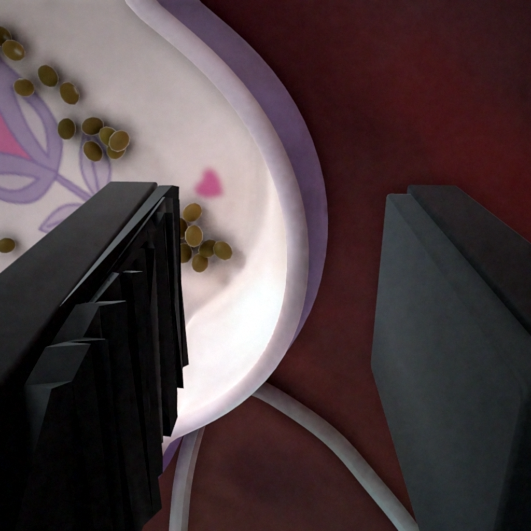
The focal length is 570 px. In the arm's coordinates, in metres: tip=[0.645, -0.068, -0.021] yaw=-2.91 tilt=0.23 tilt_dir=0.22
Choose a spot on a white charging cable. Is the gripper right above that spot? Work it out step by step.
White charging cable: at (358, 465)
Spot straight below the gripper: (286, 270)
Offset right in the image: about 0.013 m
Offset up in the image: about -0.059 m
Image right, in the arm's axes = (cos(yaw), sin(yaw)) = (cos(-2.91), sin(-2.91)) = (-0.973, -0.230)
Image up, in the arm's axes = (-sin(yaw), cos(yaw)) = (0.230, -0.973)
Move = offset right * image right + offset up * image up = 0.013 * (-0.973, -0.230) + (-0.059) * (0.230, -0.973) = (-0.026, 0.054) m
New position = tip + move = (0.645, -0.068) + (-0.026, 0.054) = (0.619, -0.014) m
Distance to move = sqrt((-0.026)^2 + 0.054^2) = 0.060 m
Lined up (within 0.02 m)? 0.060 >= 0.02, so no
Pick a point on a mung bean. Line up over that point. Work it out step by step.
Mung bean: at (65, 131)
Spot straight below the gripper: (286, 270)
Offset right in the image: about -0.057 m
Offset up in the image: about 0.012 m
Image right, in the arm's axes = (cos(yaw), sin(yaw)) = (cos(-2.91), sin(-2.91)) = (-0.973, -0.230)
Image up, in the arm's axes = (-sin(yaw), cos(yaw)) = (0.230, -0.973)
Move = offset right * image right + offset up * image up = -0.057 * (-0.973, -0.230) + 0.012 * (0.230, -0.973) = (0.058, 0.001) m
New position = tip + move = (0.645, -0.068) + (0.058, 0.001) = (0.703, -0.067) m
Distance to move = sqrt(0.058^2 + 0.001^2) = 0.058 m
Lined up already (within 0.02 m)? 0.058 >= 0.02, so no
